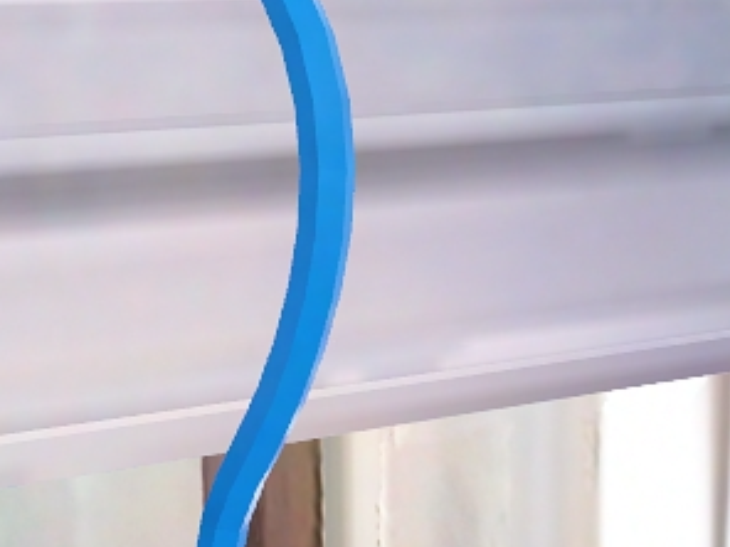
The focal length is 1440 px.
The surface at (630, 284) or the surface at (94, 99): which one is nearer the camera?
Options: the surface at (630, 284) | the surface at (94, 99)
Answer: the surface at (94, 99)
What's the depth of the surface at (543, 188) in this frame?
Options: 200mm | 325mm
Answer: 200mm
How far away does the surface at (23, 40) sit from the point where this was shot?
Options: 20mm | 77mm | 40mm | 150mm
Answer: 150mm
